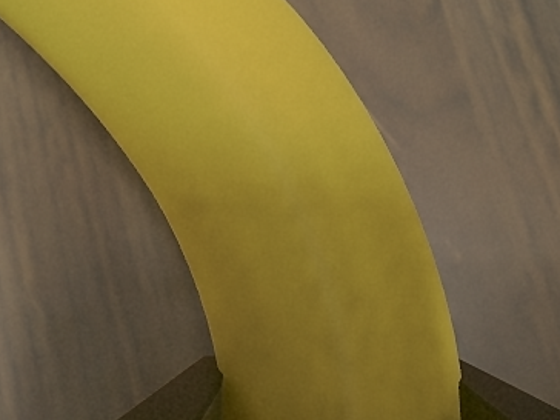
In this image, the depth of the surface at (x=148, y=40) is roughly 94 mm.
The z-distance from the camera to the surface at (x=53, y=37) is 102 mm.
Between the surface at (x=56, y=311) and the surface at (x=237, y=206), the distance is 78 mm.
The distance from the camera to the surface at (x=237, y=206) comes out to 90 mm.
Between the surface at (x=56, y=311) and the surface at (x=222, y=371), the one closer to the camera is the surface at (x=222, y=371).
